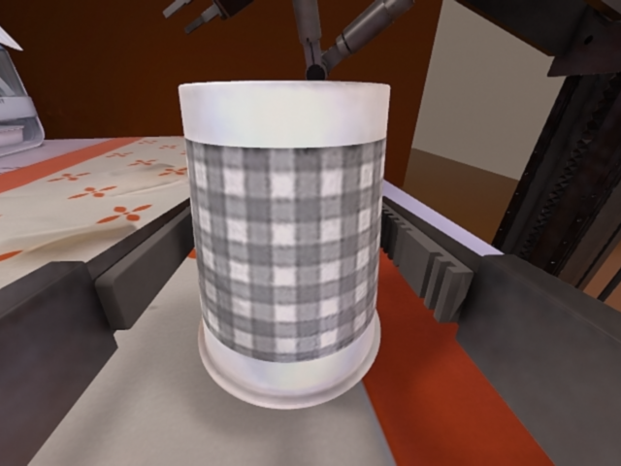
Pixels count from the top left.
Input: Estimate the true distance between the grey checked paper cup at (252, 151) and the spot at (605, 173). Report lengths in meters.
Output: 0.541
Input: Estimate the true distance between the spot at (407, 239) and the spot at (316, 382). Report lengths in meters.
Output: 0.051
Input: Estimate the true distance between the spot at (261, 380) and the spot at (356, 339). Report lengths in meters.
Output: 0.031
